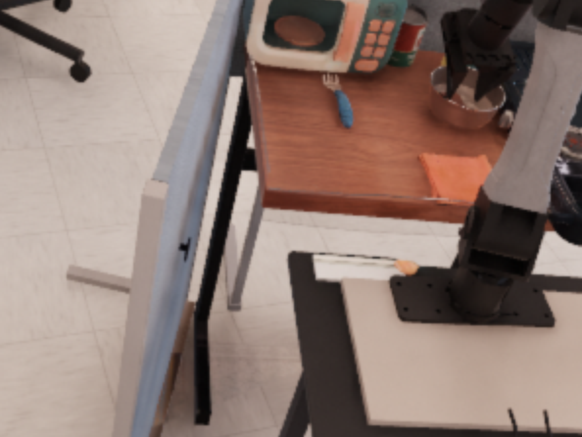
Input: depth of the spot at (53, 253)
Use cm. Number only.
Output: 195
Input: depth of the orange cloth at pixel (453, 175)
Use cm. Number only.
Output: 125
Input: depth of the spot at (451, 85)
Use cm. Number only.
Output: 131
